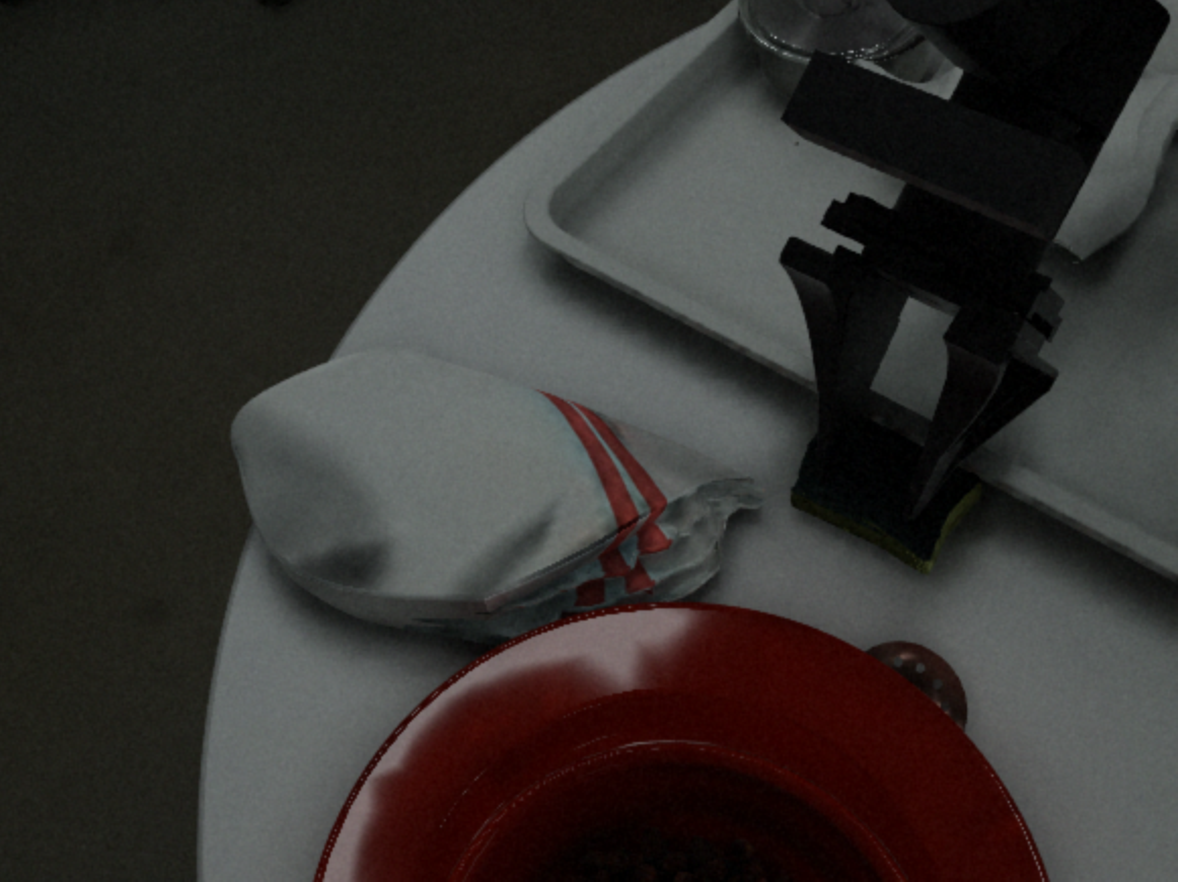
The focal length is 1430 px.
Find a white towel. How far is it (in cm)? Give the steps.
Position in the image: (597, 497)
Opposite edges: (231, 436), (705, 583)
Size in pixels = √((705 − 231)² + (583 − 436)²) = 496 px
Real size ≈ 21.8 cm
Distance from the camera = focal length × real size / size in pixels = 1430 × 21.8 / 496 = 62.9 cm
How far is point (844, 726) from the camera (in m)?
0.529
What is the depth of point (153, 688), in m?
1.428
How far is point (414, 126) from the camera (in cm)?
189.4
